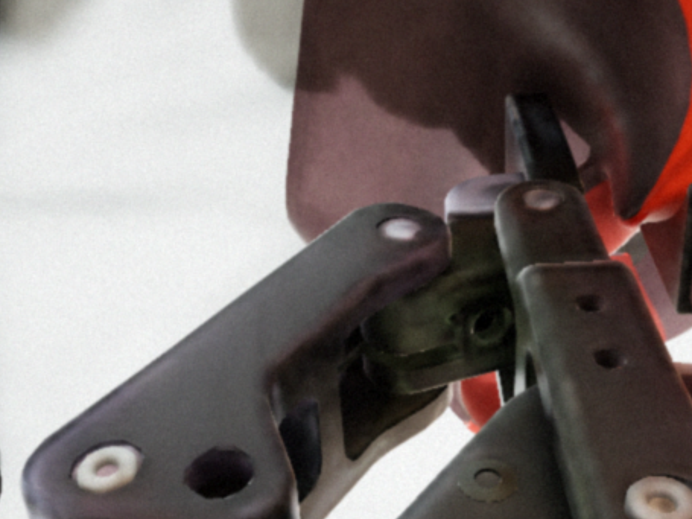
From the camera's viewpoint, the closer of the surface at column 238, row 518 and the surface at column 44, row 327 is the surface at column 238, row 518.
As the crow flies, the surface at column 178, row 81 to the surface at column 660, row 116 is 14 centimeters.
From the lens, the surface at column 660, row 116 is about 14 centimeters away.
